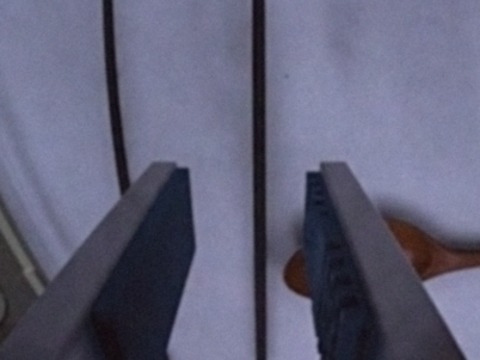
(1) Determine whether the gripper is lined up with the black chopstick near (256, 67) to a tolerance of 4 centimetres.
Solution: Yes
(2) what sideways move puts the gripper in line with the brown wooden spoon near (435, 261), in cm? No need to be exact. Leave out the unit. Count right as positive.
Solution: 8
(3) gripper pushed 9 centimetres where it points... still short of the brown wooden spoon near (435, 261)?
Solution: No
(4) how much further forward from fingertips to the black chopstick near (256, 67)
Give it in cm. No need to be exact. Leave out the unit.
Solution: 5
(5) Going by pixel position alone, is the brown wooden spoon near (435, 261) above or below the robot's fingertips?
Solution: Below
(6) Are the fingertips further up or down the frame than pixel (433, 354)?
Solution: Up
